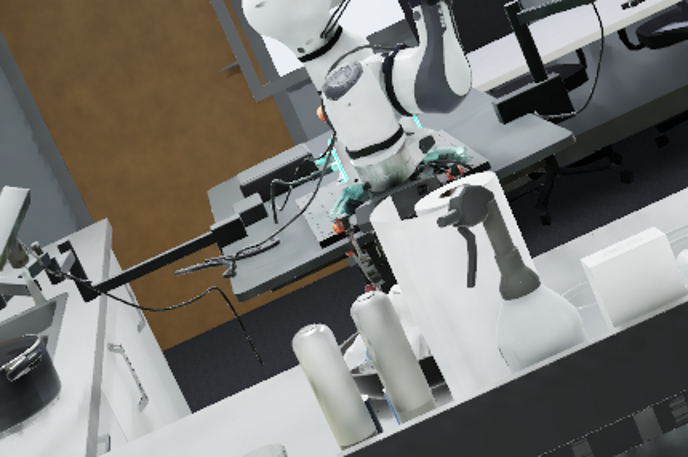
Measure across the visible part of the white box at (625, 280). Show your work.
True span ≈ 9.7 cm
Opposite edges: (595, 294), (675, 258)
Span in pixels = √((675 − 595)² + (294 − 258)²) = 88 px
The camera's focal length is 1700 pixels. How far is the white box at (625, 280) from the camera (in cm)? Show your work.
Depth = focal length × true span / span in pixels = 1700 × 9.7 / 88 = 187.4 cm
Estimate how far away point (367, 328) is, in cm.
200.6
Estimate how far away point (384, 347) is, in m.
2.009
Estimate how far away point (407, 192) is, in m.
2.450
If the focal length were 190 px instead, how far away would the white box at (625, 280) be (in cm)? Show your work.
Depth = focal length × true span / span in pixels = 190 × 9.7 / 88 = 20.9 cm
